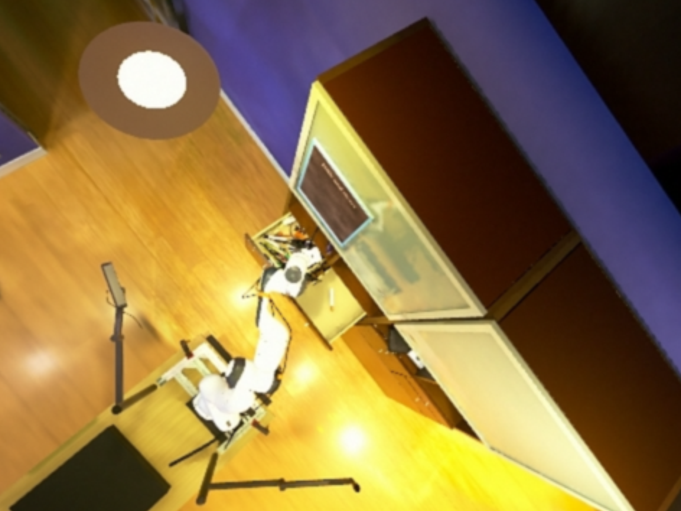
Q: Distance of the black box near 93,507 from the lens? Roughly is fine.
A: 1.9 meters
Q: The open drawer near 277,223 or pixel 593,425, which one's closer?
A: pixel 593,425
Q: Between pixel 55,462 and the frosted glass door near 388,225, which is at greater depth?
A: pixel 55,462
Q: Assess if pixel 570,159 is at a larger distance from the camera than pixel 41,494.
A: no
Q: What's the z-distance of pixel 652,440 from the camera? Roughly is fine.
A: 1.0 meters
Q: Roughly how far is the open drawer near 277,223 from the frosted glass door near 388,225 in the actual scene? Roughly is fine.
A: 1.0 meters
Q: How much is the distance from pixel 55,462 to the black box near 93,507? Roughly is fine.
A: 0.3 meters
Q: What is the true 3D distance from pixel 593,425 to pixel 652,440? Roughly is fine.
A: 0.2 meters
